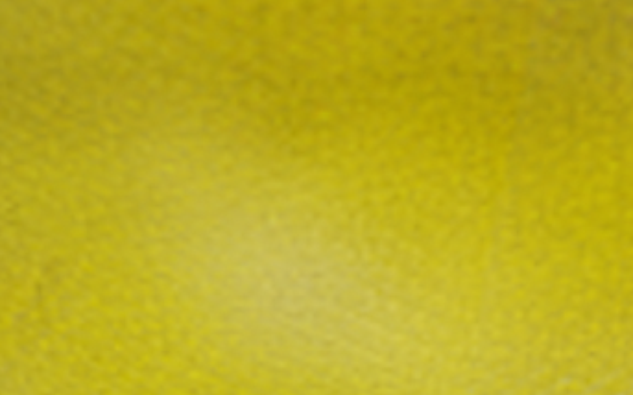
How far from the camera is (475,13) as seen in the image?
99 mm

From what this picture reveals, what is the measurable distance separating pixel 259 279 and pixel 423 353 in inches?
0.56

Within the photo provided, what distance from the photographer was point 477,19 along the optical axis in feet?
0.327

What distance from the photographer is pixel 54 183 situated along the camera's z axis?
10.5 cm

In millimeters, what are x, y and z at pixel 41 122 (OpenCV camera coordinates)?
(-20, -5, 103)

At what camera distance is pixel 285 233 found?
0.351 feet

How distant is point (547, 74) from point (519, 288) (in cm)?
1.7

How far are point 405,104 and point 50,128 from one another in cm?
2.5

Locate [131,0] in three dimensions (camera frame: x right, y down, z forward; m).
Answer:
(-0.013, -0.014, 0.099)

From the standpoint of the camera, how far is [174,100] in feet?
0.336

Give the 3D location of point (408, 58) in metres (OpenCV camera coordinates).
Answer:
(0.006, -0.010, 0.101)

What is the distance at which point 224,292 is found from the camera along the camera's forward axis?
10.9cm

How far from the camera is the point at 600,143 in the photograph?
104 mm

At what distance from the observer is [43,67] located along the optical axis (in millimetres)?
101

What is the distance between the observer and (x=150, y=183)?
105mm

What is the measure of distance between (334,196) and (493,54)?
0.051ft
